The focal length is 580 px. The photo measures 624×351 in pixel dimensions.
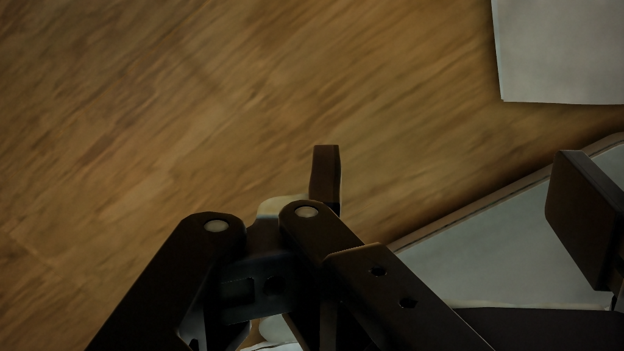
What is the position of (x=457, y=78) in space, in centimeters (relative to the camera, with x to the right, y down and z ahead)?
(6.2, -4.1, 24.5)

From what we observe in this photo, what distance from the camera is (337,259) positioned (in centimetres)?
9.7

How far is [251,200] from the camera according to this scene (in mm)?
294

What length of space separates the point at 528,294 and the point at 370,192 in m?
0.096

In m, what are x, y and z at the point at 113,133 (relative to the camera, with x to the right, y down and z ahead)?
(-0.095, -0.020, 0.277)

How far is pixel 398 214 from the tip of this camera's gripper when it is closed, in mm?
122

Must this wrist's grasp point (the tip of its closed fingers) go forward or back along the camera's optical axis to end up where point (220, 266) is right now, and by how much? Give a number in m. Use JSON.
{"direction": "back", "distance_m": 0.062}

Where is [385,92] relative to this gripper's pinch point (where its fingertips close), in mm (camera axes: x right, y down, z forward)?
(-5, -35, 82)

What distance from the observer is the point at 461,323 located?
0.082 meters

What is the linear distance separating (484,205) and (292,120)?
9.8 centimetres

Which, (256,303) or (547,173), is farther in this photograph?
(547,173)

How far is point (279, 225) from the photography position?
0.120 meters

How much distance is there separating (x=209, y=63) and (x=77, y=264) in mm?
158

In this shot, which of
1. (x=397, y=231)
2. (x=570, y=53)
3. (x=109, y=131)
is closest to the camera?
(x=570, y=53)

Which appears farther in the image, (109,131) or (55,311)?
(55,311)

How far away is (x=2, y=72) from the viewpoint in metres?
0.263

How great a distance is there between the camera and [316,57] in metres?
0.245

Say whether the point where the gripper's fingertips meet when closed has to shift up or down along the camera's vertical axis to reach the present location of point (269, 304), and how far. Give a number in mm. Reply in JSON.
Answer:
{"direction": "down", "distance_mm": 28}

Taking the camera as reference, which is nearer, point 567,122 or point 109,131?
point 567,122

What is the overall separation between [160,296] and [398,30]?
17.2 cm

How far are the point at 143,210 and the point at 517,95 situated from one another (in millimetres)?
193

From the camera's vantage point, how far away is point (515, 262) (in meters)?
0.279

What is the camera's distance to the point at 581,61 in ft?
0.745

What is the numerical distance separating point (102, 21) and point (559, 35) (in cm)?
18.6

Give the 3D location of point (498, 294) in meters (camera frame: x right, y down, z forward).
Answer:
(0.094, 0.060, 0.291)

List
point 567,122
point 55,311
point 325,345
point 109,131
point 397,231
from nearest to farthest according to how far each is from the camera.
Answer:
point 325,345
point 567,122
point 109,131
point 397,231
point 55,311

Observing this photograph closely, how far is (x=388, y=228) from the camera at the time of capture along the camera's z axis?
0.297 meters
